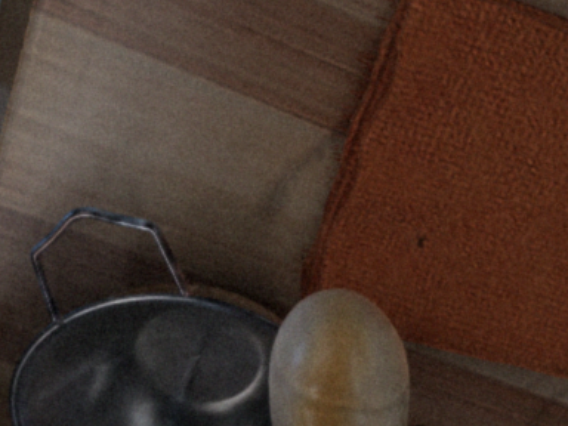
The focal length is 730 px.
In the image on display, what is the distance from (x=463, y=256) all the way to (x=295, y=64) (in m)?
0.07

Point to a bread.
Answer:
[315,348]

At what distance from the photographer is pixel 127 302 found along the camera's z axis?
0.19 metres

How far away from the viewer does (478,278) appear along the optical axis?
0.676ft

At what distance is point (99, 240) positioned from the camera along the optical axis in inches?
8.47

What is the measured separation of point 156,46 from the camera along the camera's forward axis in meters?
0.18

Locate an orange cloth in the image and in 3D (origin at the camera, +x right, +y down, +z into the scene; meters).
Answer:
(561, 145), at (0.072, -0.017, 0.182)

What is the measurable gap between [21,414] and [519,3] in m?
0.17

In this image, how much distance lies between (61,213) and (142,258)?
2.6 centimetres

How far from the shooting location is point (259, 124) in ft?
0.63

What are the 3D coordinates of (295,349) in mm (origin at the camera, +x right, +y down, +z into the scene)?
(2, 27, 145)

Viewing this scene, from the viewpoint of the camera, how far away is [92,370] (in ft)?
0.77

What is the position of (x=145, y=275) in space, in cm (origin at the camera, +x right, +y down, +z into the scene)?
(-4.1, 1.9, 22.1)

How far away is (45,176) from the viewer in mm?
205

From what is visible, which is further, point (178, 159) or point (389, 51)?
point (178, 159)

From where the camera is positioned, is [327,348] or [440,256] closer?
[327,348]

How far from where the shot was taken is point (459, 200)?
0.632ft

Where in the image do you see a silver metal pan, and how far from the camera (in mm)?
(138, 374), 241 mm

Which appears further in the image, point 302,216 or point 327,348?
point 302,216

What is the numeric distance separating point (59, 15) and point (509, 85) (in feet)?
0.37
